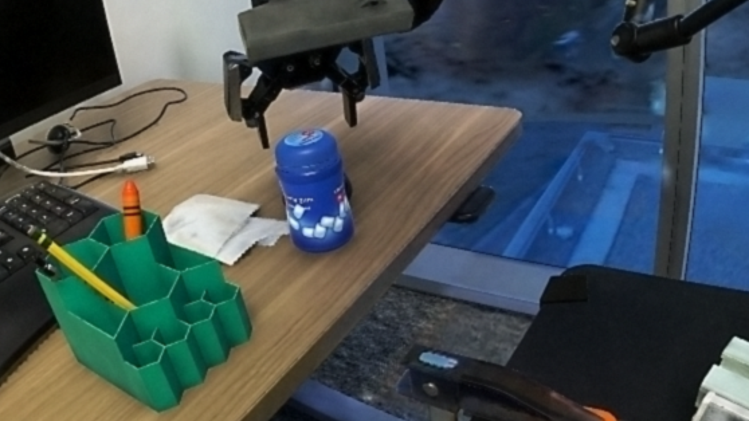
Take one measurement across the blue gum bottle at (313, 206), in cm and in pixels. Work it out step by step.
True size ≈ 5.3 cm
Endpoints: (287, 211), (347, 200)
Size in pixels = √((347 − 287)² + (211 − 200)²) = 61 px
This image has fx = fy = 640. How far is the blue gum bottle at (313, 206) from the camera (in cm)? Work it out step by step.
Distance = focal length × true size / size in pixels = 640 × 5.3 / 61 = 55.6 cm
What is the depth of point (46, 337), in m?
0.447
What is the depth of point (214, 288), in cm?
44.1
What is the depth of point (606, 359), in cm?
33.3
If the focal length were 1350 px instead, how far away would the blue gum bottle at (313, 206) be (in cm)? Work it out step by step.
Distance = focal length × true size / size in pixels = 1350 × 5.3 / 61 = 117.3 cm
